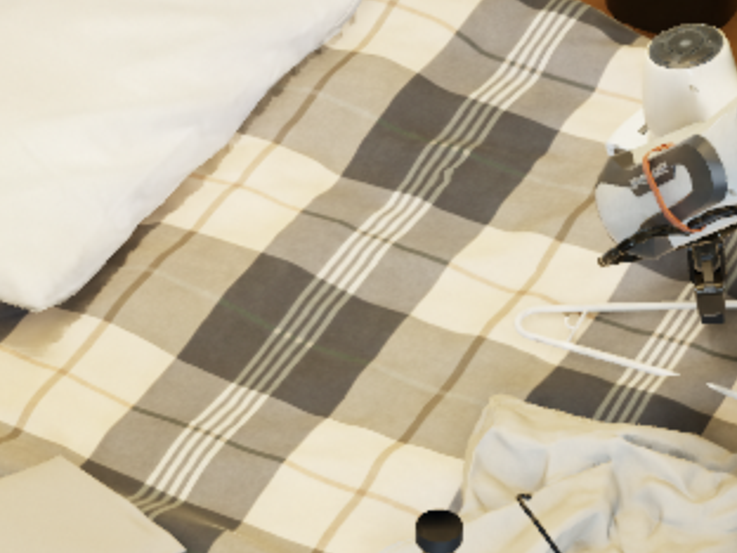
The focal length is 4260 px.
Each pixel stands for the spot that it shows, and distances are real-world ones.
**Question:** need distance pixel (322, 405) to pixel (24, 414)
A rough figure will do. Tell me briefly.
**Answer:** 1 foot or so.

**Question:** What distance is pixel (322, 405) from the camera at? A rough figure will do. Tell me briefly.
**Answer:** Approximately 13 feet.

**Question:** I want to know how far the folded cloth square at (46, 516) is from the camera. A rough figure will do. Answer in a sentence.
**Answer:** The camera is 12 feet from the folded cloth square at (46, 516).

